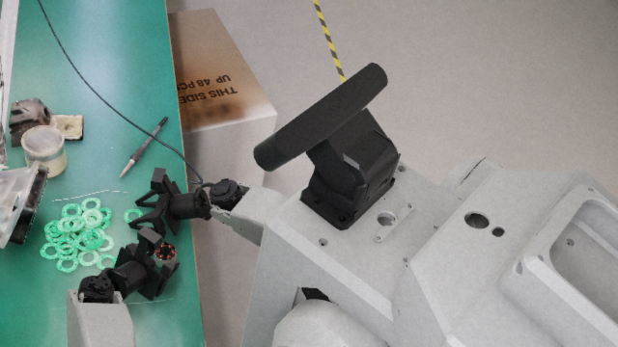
1. Estimate the distance from the camera to the soldering iron holder at 18,124. Use meters.
1.61
2. Compute the depth of the cleaning sponge at 74,126 in camera coordinates. Use meters.
1.69
3. The spot at pixel 314,66 closer than the spot at pixel 47,198?
No
